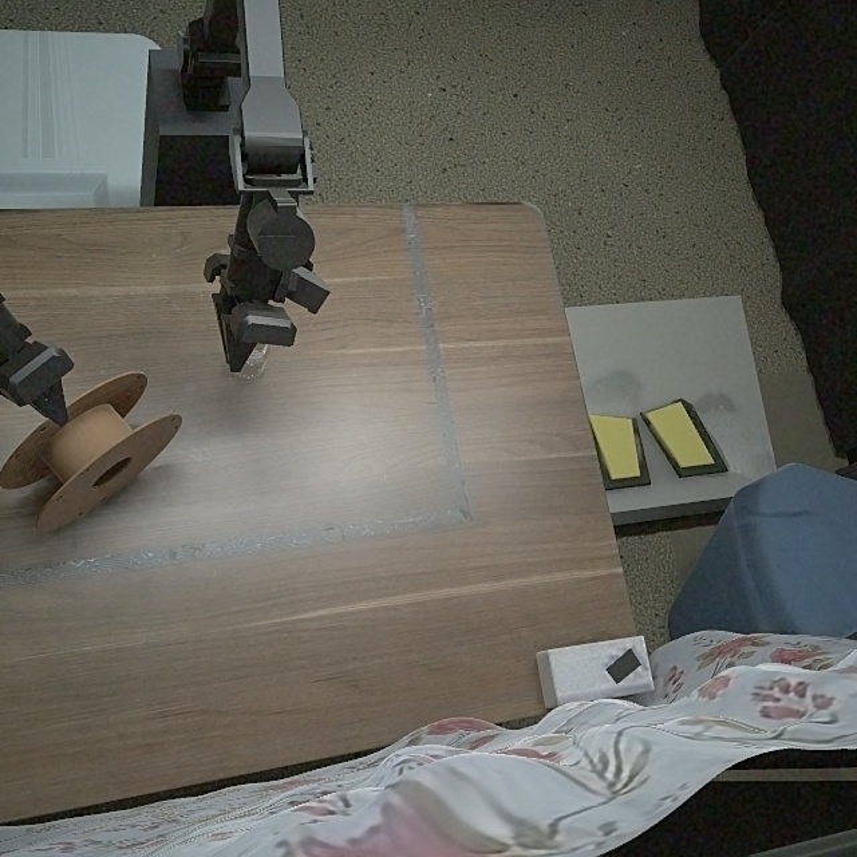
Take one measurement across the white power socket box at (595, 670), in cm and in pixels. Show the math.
Physical size ≈ 14.4 cm
Endpoints: (541, 680), (649, 662)
Apparent size = √((649 - 541)² + (680 - 662)²) = 109 px
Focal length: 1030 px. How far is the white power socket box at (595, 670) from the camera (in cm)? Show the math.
Depth = focal length · physical size / apparent size = 1030 · 14.4 / 109 = 136.1 cm
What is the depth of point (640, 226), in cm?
270.2
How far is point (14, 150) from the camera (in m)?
1.874
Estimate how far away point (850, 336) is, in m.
2.537
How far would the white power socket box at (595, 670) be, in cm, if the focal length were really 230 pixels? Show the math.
Depth = focal length · physical size / apparent size = 230 · 14.4 / 109 = 30.4 cm
